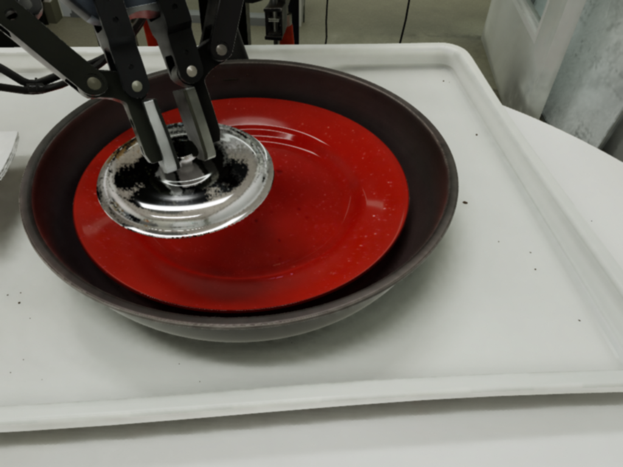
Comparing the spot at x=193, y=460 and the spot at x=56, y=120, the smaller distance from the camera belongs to the spot at x=193, y=460.
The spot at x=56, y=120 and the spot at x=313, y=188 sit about 27.7 centimetres from each other.
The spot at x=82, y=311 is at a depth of 34.3 centimetres.
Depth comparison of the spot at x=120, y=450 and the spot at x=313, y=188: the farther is the spot at x=313, y=188.
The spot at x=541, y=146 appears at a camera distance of 50.8 centimetres.
